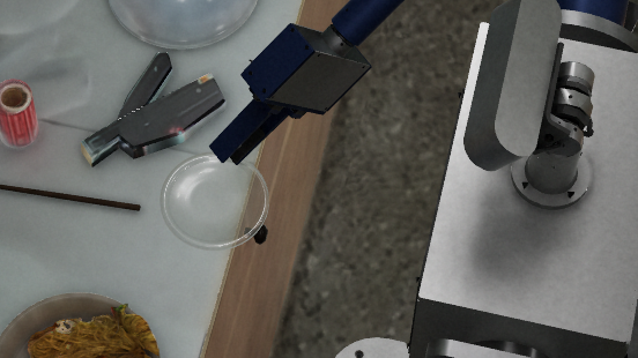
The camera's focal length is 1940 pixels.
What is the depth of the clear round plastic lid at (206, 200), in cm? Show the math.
Actual size ≈ 13.1 cm
Opposite edges: (160, 189), (266, 215)
Size in the image = √((266 − 160)² + (215 − 189)²) = 109 px
Distance = focal length × actual size / size in the image = 1940 × 13.1 / 109 = 233.2 cm
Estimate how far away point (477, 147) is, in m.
1.519
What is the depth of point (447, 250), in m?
1.640
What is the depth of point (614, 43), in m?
1.773
